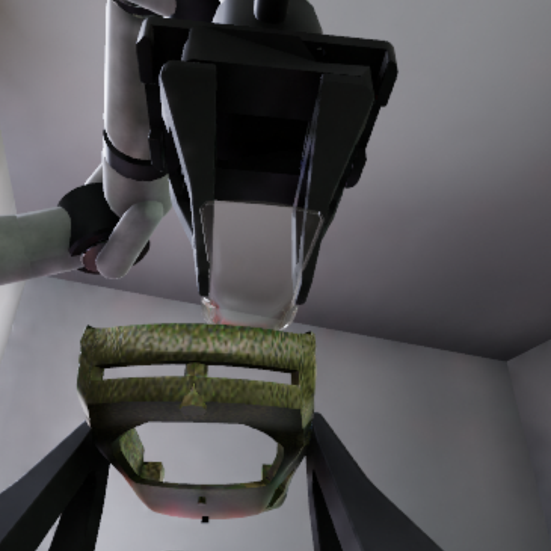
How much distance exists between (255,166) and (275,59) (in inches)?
1.79

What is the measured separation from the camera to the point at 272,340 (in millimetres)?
93

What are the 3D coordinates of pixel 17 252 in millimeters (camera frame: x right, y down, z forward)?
(-256, -20, 454)

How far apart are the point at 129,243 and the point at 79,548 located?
38.7 cm

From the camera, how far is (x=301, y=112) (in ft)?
0.638

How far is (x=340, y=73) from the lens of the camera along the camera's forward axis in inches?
7.22

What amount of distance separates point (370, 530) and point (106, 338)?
0.198 ft

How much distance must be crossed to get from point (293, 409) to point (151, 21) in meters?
0.168

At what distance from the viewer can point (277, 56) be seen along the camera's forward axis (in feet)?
0.624

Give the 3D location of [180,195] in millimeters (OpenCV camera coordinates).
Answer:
(-42, -33, 208)

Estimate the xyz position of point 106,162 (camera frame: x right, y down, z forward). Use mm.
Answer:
(-152, -98, 425)

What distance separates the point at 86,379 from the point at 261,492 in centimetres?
5.3

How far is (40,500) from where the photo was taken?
0.081 m

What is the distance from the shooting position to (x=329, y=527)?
10.7 centimetres

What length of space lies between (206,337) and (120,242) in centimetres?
40.1

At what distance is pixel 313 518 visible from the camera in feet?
0.368

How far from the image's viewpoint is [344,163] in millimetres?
173

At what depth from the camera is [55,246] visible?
467 millimetres
